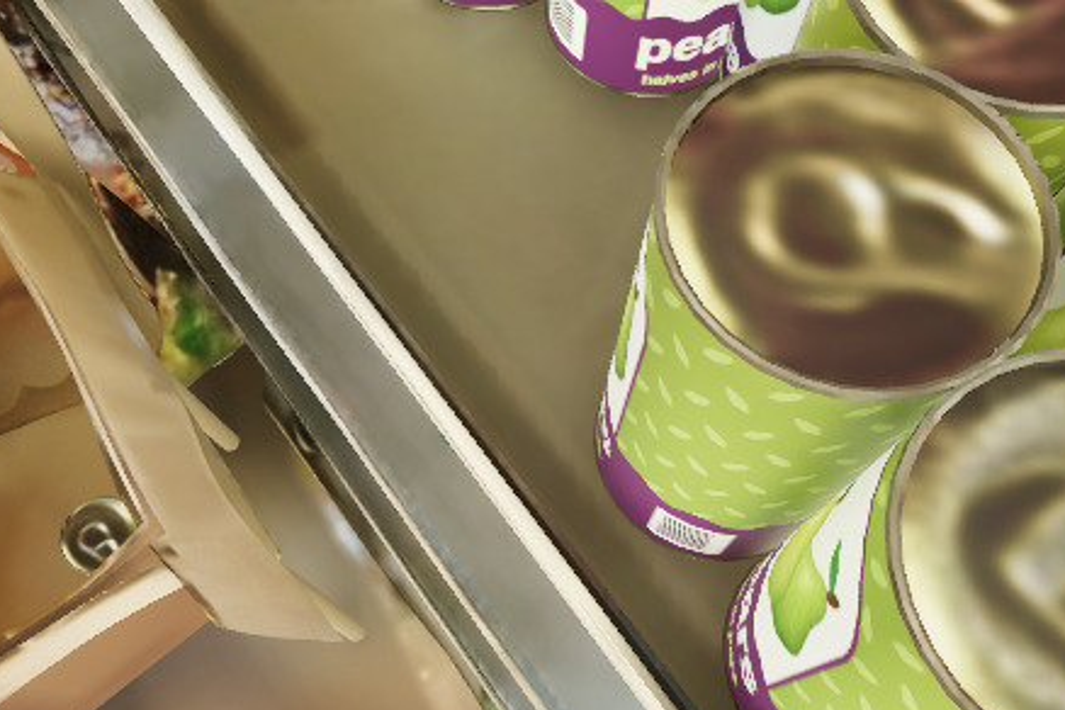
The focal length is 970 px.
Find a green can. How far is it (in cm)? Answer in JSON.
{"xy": [742, 353], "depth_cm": 12.9}
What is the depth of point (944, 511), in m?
0.12
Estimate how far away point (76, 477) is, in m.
0.80
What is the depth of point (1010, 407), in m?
0.13
